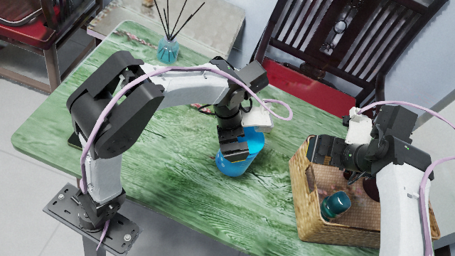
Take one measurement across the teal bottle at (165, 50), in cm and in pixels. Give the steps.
Real span ≈ 6.7 cm
Opposite edges: (157, 49), (177, 53)
Span in pixels = sqrt((177 - 157)^2 + (53 - 49)^2) = 20 px
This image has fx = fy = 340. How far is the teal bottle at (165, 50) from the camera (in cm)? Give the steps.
Distance = focal length * real span / span in pixels = 340 * 6.7 / 20 = 113.9 cm
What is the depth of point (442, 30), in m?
1.544
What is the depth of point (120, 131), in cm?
44.0
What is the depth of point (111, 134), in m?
0.436
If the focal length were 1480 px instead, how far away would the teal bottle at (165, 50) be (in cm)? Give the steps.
Distance = focal length * real span / span in pixels = 1480 * 6.7 / 20 = 495.8 cm
